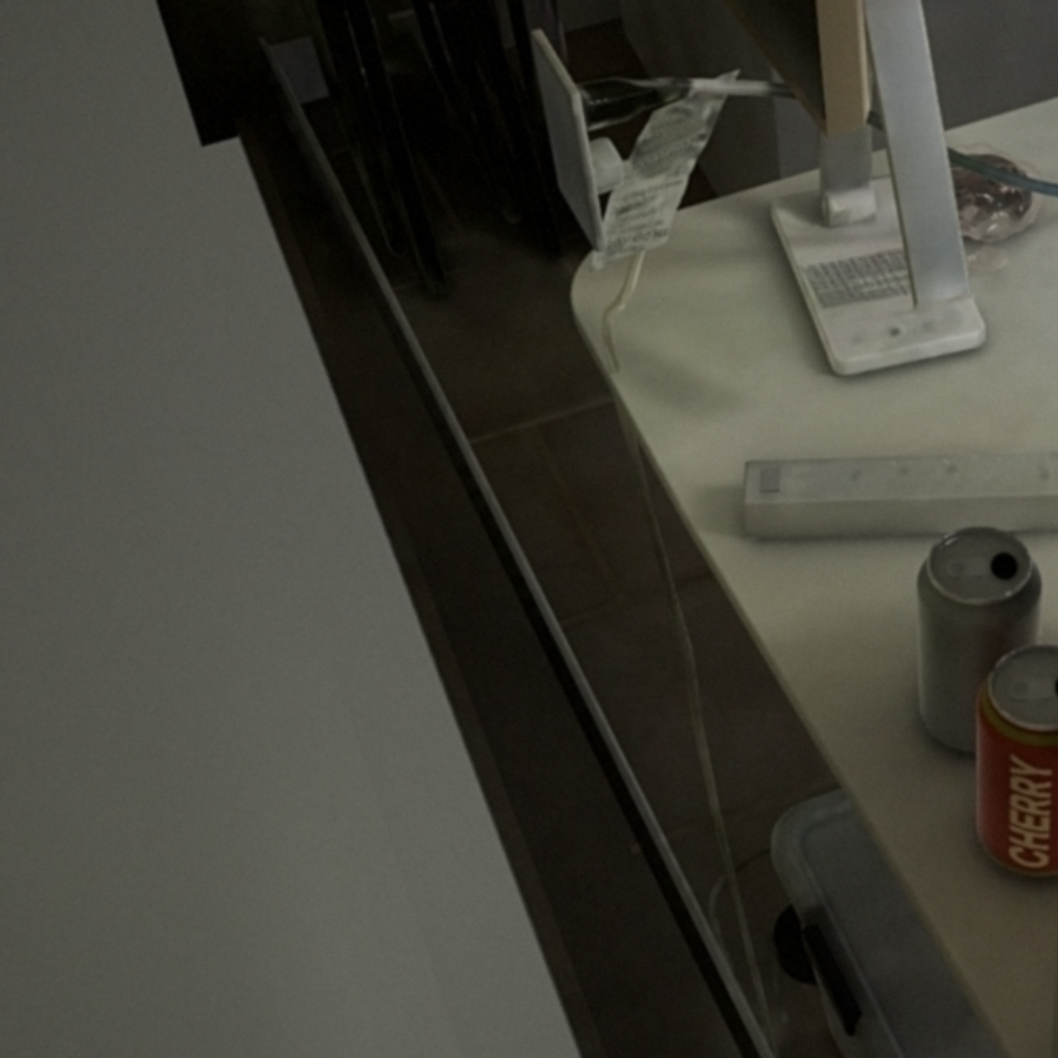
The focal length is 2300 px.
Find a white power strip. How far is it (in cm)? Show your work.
Location: (1049, 486)
Endpoints: (910, 456), (912, 533)
Size in pixels = sqrt((912 - 910)^2 + (533 - 456)^2) = 77 px
True size ≈ 4.6 cm
Distance from the camera = focal length * true size / size in pixels = 2300 * 4.6 / 77 = 137.4 cm
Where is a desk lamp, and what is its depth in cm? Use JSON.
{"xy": [863, 239], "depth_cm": 154.4}
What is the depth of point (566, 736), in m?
2.252
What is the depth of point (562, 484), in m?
2.496
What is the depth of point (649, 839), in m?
2.066
